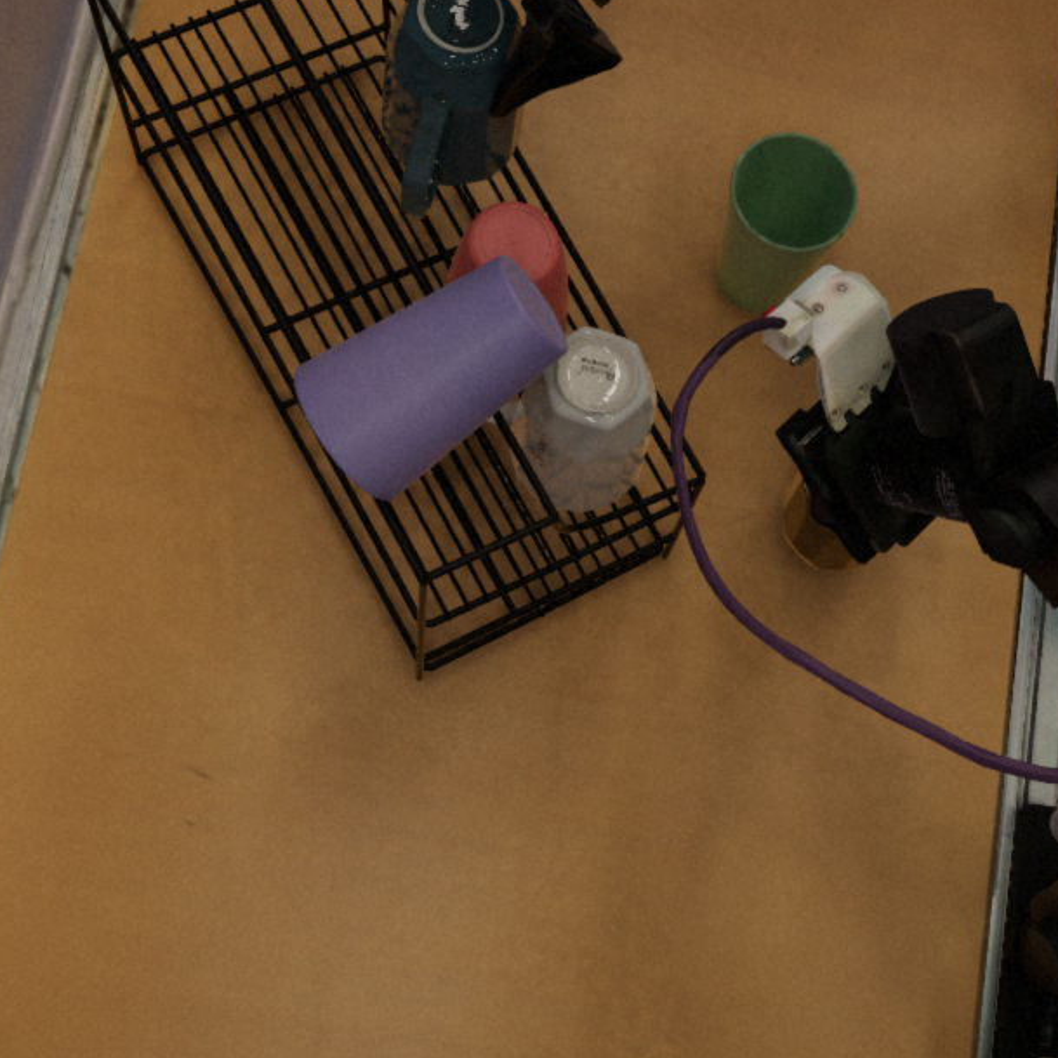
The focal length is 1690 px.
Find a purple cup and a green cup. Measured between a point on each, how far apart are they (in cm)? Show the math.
Purple cup: pixel (492, 330), depth ≈ 87.5 cm
Green cup: pixel (805, 209), depth ≈ 121.6 cm
Difference across the image ≈ 24.5 cm
Depth difference = 121.6 - 87.5 = 34.1 cm
Total distance = sqrt(difference across the image^2 + depth difference^2) = sqrt(24.5^2 + 34.1^2) = 42.0 cm
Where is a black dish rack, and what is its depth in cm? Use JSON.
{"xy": [640, 506], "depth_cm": 102.0}
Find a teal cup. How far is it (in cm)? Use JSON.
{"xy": [443, 33], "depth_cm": 91.6}
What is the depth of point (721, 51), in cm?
130.3
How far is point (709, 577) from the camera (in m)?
0.805
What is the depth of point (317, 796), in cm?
113.2
